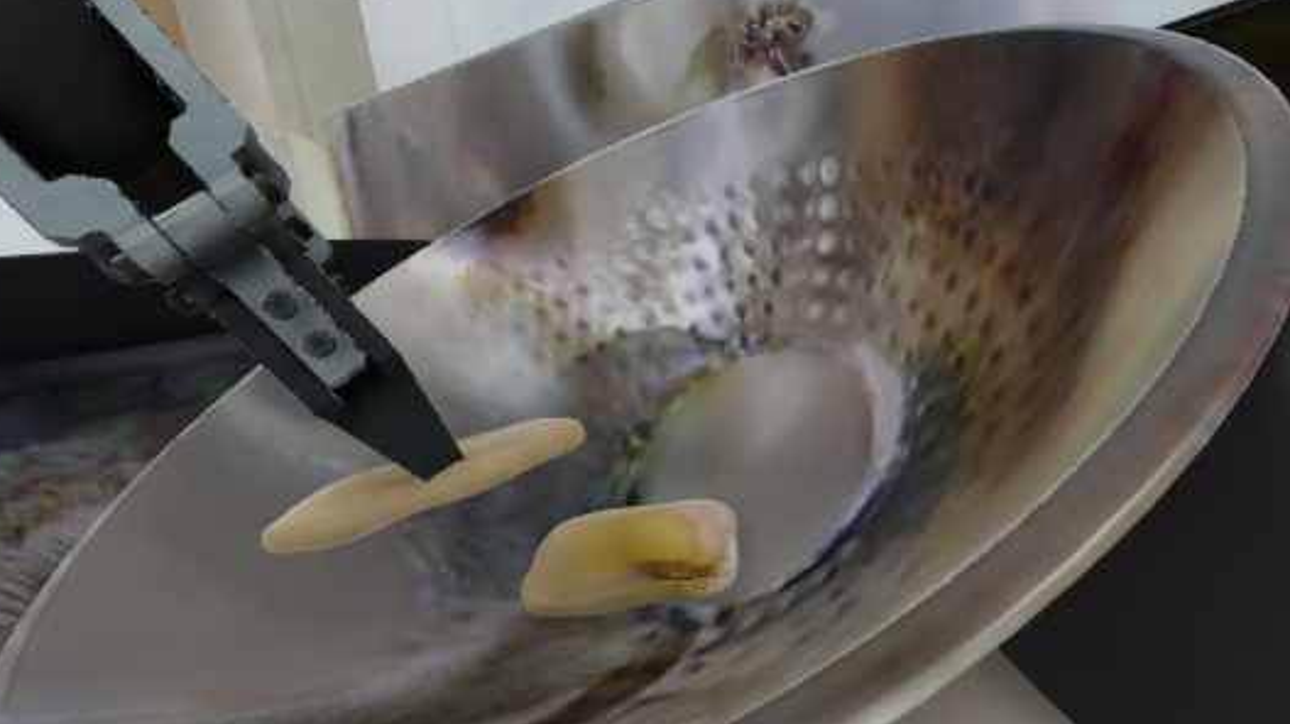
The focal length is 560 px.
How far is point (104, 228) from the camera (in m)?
0.094
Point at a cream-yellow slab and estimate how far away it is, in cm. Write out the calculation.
Location: (588, 583)
Edge pixels: (526, 573), (736, 543)
Size in pixels = sqrt((736 - 526)**2 + (573 - 543)**2) = 212 px
Actual size ~ 7.4 cm
Distance from the camera = focal length * actual size / size in pixels = 560 * 7.4 / 212 = 19.5 cm
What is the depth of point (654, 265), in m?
0.288
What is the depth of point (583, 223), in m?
0.293
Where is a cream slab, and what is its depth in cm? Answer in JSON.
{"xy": [525, 448], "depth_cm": 13.7}
